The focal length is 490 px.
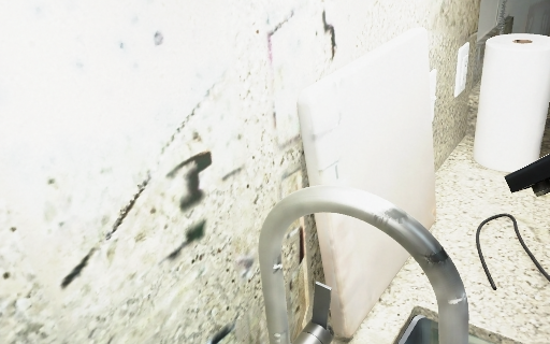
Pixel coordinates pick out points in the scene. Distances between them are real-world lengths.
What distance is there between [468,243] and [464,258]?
4.8 cm

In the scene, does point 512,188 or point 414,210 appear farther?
point 414,210

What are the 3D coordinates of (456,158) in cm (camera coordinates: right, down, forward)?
(44.6, -3.3, 121.2)

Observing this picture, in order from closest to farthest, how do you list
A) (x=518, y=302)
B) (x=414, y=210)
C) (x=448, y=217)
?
1. (x=518, y=302)
2. (x=414, y=210)
3. (x=448, y=217)

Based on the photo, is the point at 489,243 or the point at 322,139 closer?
the point at 322,139

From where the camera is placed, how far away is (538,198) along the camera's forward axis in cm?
102.6

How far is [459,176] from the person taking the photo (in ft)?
3.712

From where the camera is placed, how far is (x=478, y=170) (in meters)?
1.151

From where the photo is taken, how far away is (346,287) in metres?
0.698

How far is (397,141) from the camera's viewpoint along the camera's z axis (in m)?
0.786

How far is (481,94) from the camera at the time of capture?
1.115 m

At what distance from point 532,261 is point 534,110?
369 millimetres

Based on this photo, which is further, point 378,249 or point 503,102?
point 503,102

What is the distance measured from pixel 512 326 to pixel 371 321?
20.7 centimetres

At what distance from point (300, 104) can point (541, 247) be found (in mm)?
581

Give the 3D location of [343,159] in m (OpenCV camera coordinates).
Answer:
(0.090, -0.016, 0.650)

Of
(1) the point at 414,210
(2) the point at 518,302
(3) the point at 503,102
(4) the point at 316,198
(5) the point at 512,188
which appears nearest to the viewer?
(4) the point at 316,198

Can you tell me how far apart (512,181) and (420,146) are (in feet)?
1.032

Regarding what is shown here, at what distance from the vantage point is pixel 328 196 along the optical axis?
16.61 inches

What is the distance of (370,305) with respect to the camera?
2.523 feet

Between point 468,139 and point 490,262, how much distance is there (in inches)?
20.62

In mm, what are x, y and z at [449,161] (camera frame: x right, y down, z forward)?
(426, -25, 1200)

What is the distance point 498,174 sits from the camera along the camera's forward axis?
112.5 cm
